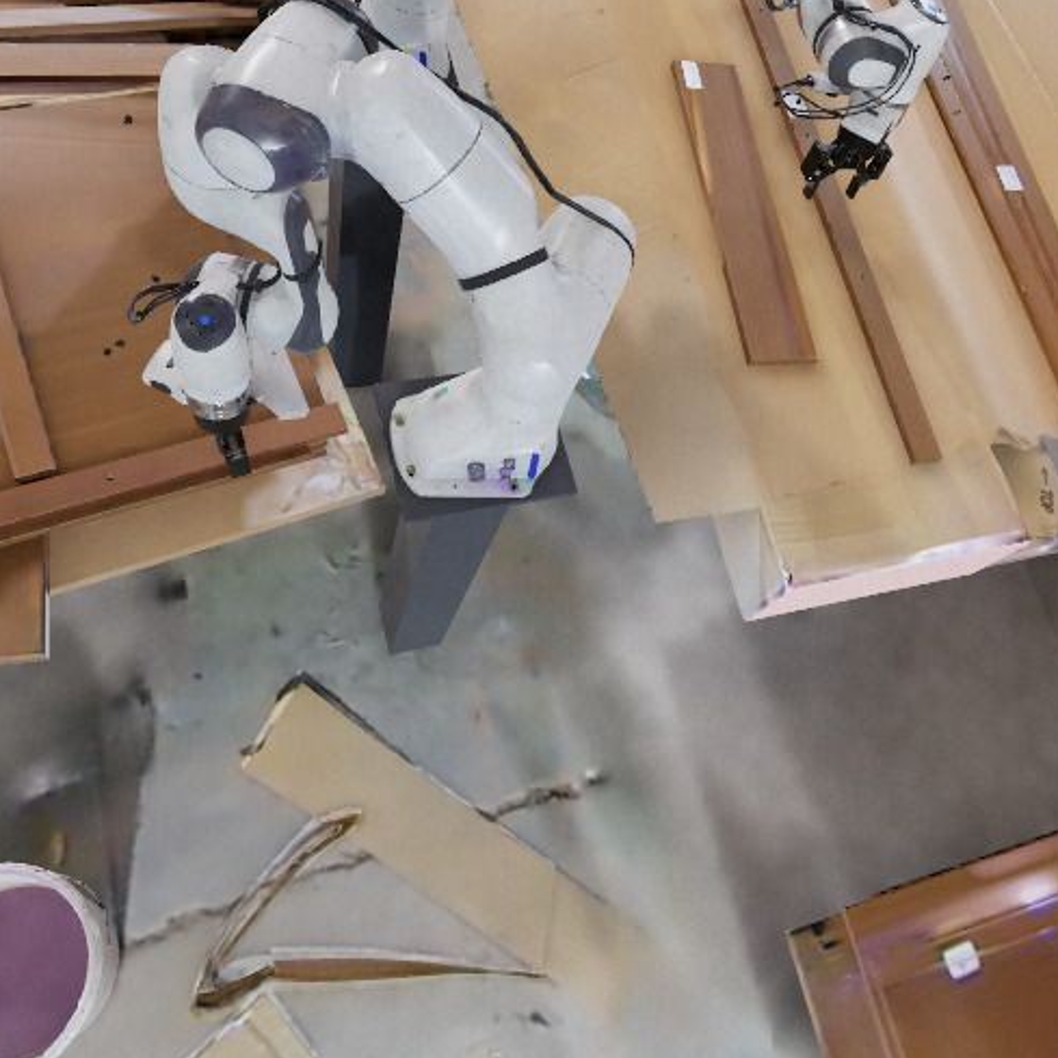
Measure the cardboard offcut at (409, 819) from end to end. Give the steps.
Actual size ≈ 68.0 cm
Opposite edges: (272, 726), (549, 915)
Size in pixels = √((549 - 272)² + (915 - 726)²) = 335 px
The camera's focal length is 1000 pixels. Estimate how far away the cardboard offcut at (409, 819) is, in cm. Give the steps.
Depth = focal length · actual size / size in pixels = 1000 · 68.0 / 335 = 203.0 cm
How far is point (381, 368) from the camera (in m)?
2.345
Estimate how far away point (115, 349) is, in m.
1.484
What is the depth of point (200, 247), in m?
1.588
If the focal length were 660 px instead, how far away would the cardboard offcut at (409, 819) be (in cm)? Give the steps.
Depth = focal length · actual size / size in pixels = 660 · 68.0 / 335 = 134.0 cm
